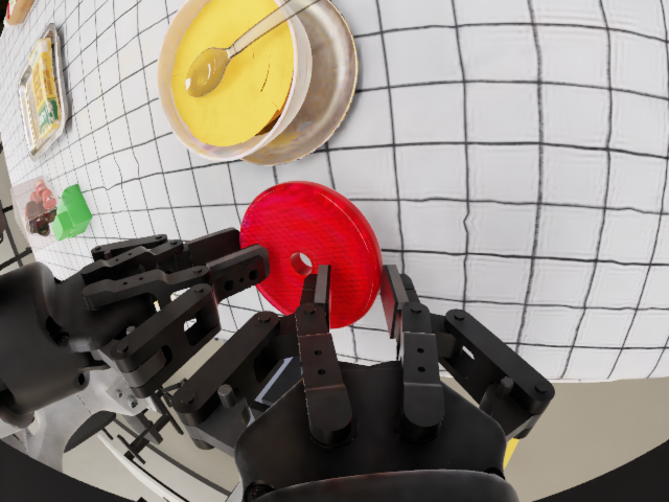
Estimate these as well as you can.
Checking: how far is the yellow curry box at (42, 63) from my camera right now (m)? No need to be exact.
=> 0.29 m
Checking: how far is the clear box at (32, 201) from my camera right now (m)? No need to be exact.
=> 0.41 m
Checking: how far is the spoon at (205, 64) from my camera right now (m)? No need to be exact.
=> 0.18 m
Checking: how far is the surface at (575, 3) from my camera right now (m)? No need to be exact.
=> 0.12 m
Checking: how far is the silver metal tray at (27, 110) from my camera right now (m)? No need to be exact.
=> 0.40 m
Checking: how far is the bowl at (296, 32) from my camera right now (m)? No need to be exact.
=> 0.14 m
